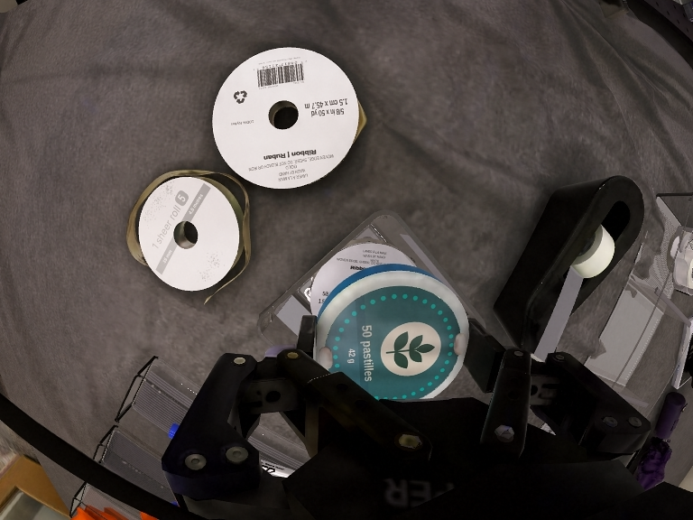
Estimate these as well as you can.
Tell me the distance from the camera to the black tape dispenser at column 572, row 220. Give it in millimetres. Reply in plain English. Depth: 199mm.
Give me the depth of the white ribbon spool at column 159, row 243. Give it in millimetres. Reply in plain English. Estimated at 216mm.
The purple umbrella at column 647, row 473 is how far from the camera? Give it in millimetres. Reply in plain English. Roughly 306mm.
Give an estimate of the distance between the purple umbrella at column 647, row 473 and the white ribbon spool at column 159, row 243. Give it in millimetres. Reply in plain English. ~757mm
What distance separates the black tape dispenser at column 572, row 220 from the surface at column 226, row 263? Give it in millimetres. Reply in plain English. I'd say 251mm.
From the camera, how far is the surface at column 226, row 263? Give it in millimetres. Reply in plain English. I'd say 221mm.
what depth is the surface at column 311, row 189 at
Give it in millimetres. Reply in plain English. About 233mm from the camera.
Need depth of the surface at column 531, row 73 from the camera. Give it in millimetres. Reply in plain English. Around 215mm.
